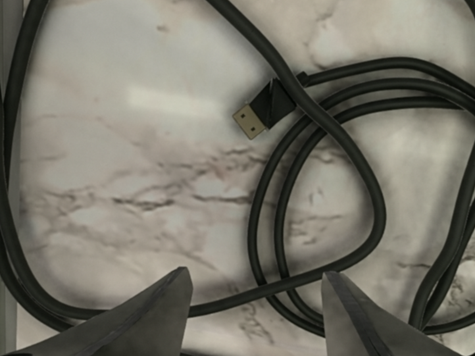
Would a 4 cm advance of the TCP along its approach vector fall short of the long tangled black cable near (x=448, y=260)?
nope
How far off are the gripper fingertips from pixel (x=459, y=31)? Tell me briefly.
Close to 14.3 cm.
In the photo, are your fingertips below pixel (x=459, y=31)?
Yep.
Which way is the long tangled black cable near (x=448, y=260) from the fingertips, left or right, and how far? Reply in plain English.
For the long tangled black cable near (x=448, y=260): 8.4 cm to the right.
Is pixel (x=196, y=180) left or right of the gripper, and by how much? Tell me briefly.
Approximately 3.5 cm to the left.
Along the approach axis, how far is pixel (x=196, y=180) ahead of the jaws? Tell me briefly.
6.9 cm along the approach axis.
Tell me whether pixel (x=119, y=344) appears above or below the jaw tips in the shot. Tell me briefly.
In the shot, pixel (x=119, y=344) is below the jaw tips.
